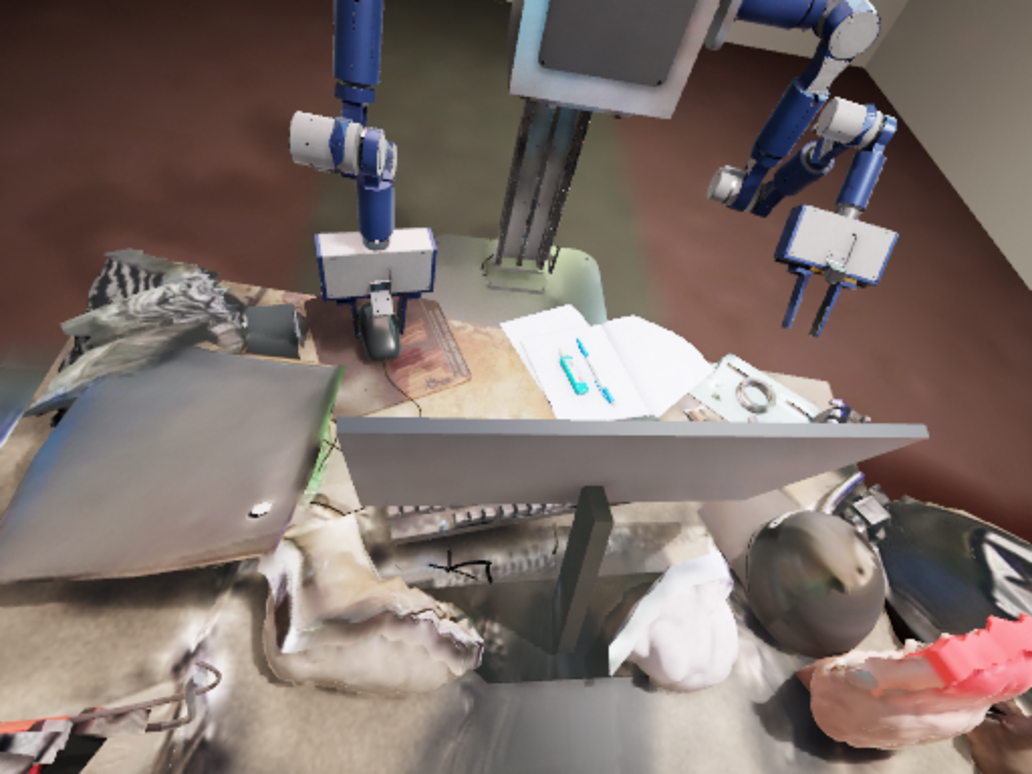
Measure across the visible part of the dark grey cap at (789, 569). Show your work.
True size ≈ 16.4 cm
Opposite edges: (745, 594), (858, 532)
Apparent size = √((858 - 745)² + (594 - 532)²) = 129 px
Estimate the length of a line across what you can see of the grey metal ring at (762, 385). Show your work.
True size ≈ 6.6 cm
Opposite edges: (740, 381), (769, 409)
Apparent size = √((769 - 740)² + (409 - 381)²) = 40 px
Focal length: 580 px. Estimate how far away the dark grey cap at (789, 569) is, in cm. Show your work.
Depth = focal length × true size / apparent size = 580 × 16.4 / 129 = 73.7 cm
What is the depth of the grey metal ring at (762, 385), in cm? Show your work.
Depth = focal length × true size / apparent size = 580 × 6.6 / 40 = 95.7 cm
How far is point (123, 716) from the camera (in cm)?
52.1
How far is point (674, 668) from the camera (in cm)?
66.2
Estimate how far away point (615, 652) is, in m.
0.67
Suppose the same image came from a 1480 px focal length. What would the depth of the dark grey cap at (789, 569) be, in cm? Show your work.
Depth = focal length × true size / apparent size = 1480 × 16.4 / 129 = 188.2 cm
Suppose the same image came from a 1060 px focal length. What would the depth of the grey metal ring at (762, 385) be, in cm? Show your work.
Depth = focal length × true size / apparent size = 1060 × 6.6 / 40 = 174.9 cm
